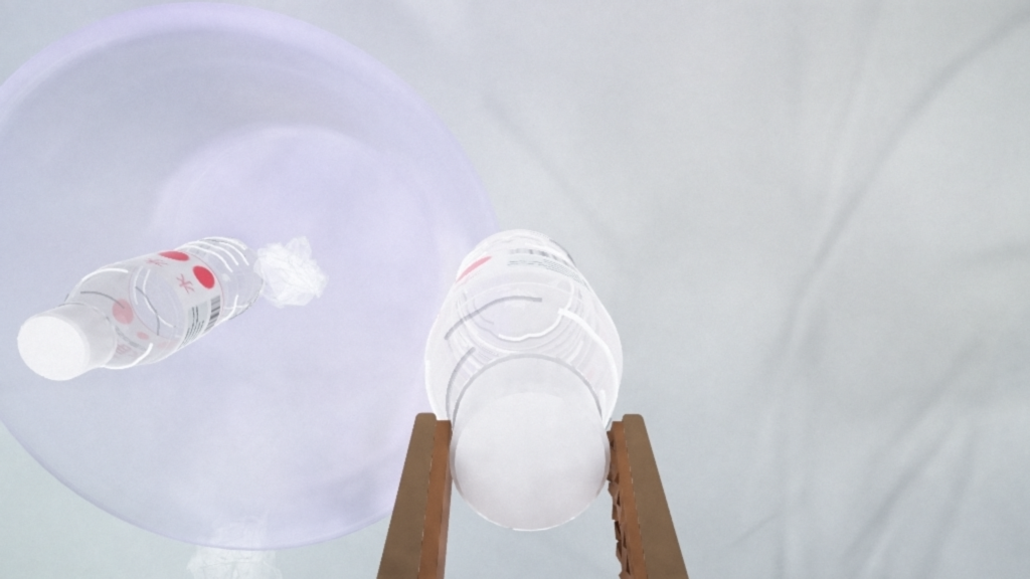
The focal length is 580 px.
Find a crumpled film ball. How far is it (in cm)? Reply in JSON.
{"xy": [296, 261], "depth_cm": 39.9}
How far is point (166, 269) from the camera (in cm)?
32.5
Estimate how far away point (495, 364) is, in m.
0.130
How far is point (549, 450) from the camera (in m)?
0.116
